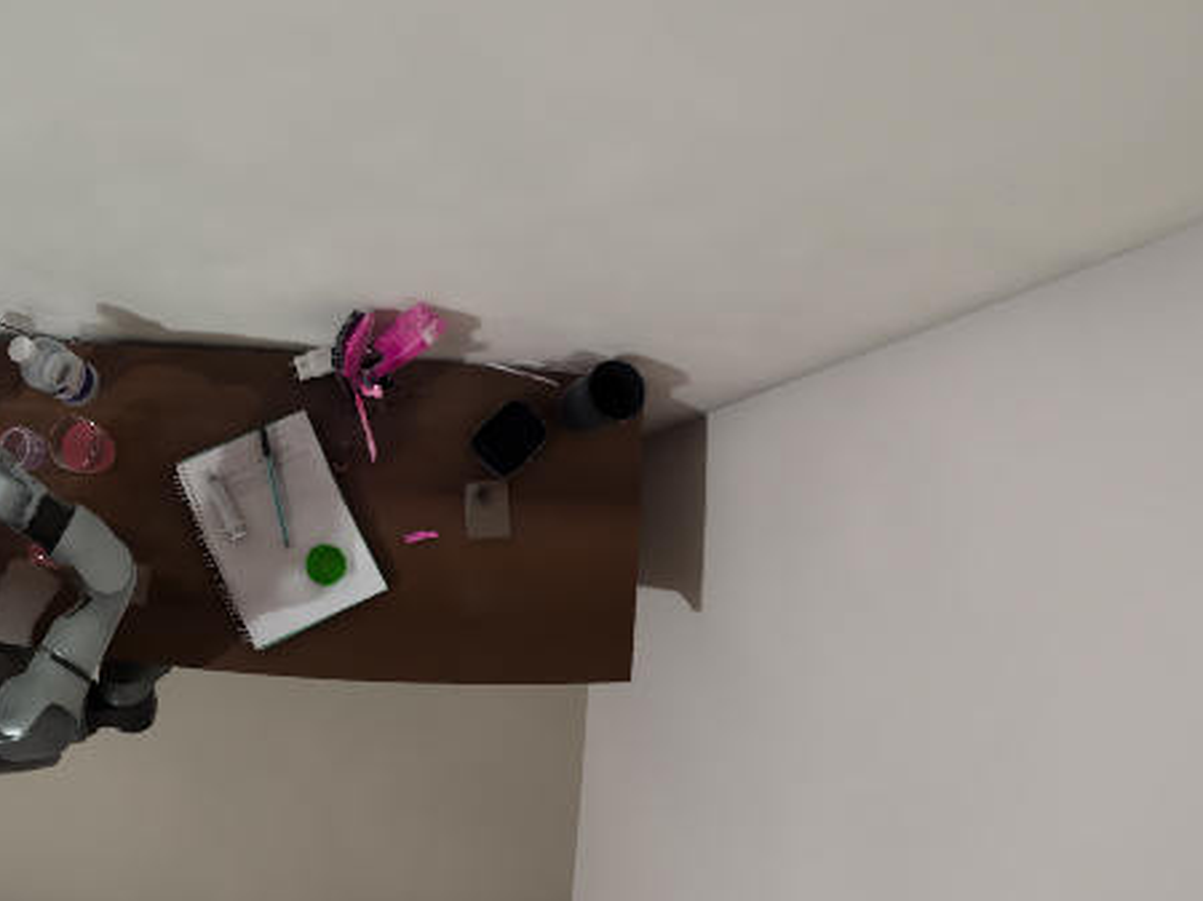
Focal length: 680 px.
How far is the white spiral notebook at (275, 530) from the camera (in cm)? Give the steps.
Real span ≈ 28.2 cm
Edge pixels: (233, 438), (318, 622)
Span in the image = sqrt((318 - 233)^2 + (622 - 438)^2) = 203 px
Distance = focal length * real span / span in the image = 680 * 28.2 / 203 = 94.5 cm
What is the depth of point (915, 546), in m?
0.742
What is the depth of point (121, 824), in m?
1.413
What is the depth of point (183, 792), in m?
1.473
